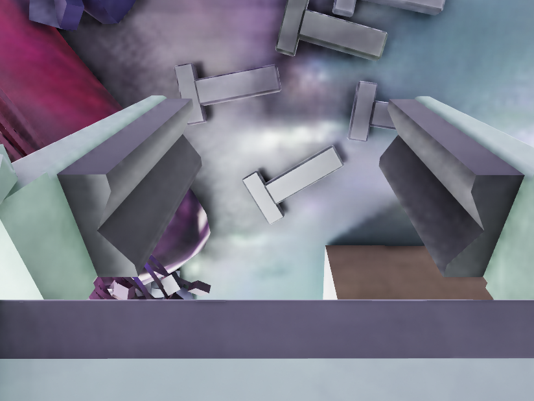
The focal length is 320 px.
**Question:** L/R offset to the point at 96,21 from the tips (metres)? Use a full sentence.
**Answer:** The lateral offset of the point at 96,21 from the gripper fingertips is 0.084 metres left.

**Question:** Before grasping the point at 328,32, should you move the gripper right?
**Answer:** yes

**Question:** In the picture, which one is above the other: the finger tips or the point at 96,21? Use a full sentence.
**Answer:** The point at 96,21 appears above the finger tips in the picture.

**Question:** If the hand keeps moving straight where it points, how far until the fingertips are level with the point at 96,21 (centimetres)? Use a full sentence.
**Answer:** Looking down the gripper's axis, the fingertips are behind the point at 96,21 by 5.8 centimetres.

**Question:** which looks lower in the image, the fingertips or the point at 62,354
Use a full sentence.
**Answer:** The point at 62,354 is lower in the image.

